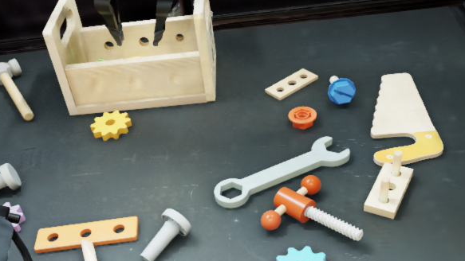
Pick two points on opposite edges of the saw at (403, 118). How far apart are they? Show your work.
True span ≈ 6.5 cm
Edges: (372, 121), (429, 116)
Apparent span = √((429 - 372)² + (121 - 116)²) = 57 px
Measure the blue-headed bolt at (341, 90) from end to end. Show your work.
True span ≈ 3.2 cm
Edges: (338, 104), (344, 78)
Apparent span = √((344 - 338)² + (104 - 78)²) = 27 px
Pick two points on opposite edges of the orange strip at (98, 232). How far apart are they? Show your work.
True span ≈ 11.1 cm
Edges: (35, 241), (137, 227)
Apparent span = √((137 - 35)² + (241 - 227)²) = 103 px
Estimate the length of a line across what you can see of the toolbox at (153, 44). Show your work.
True span ≈ 21.4 cm
Edges: (50, 57), (213, 37)
Apparent span = √((213 - 50)² + (57 - 37)²) = 164 px
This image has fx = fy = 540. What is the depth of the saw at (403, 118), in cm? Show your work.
Distance from the camera = focal length × true span / apparent span = 540 × 6.5 / 57 = 61.6 cm
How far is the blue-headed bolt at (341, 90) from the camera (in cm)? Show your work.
Distance from the camera = focal length × true span / apparent span = 540 × 3.2 / 27 = 64.0 cm
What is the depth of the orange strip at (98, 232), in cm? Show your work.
Distance from the camera = focal length × true span / apparent span = 540 × 11.1 / 103 = 58.2 cm
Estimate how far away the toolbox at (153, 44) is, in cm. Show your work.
Distance from the camera = focal length × true span / apparent span = 540 × 21.4 / 164 = 70.5 cm
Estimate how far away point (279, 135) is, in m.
0.67
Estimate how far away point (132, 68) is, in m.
0.71
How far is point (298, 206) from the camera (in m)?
0.54
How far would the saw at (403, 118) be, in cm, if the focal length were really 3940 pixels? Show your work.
Distance from the camera = focal length × true span / apparent span = 3940 × 6.5 / 57 = 449.3 cm
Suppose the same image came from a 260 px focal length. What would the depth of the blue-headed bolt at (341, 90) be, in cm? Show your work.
Distance from the camera = focal length × true span / apparent span = 260 × 3.2 / 27 = 30.8 cm
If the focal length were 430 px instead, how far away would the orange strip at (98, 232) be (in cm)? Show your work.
Distance from the camera = focal length × true span / apparent span = 430 × 11.1 / 103 = 46.3 cm
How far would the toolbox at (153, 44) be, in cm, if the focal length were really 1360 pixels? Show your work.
Distance from the camera = focal length × true span / apparent span = 1360 × 21.4 / 164 = 177.5 cm
